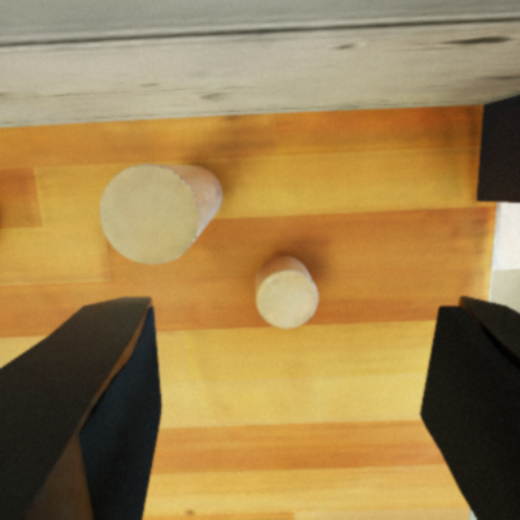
In camera coordinates, the tall wooden cylinder @ column 157, row 195 has a depth of 11.4 cm.
I need to move sideways to line up with the tall wooden cylinder @ column 157, row 195, and the move is 3.4 cm left.
The horizontal offset in the image from the tool tip to the surface at column 455, row 17 is 2.9 cm right.
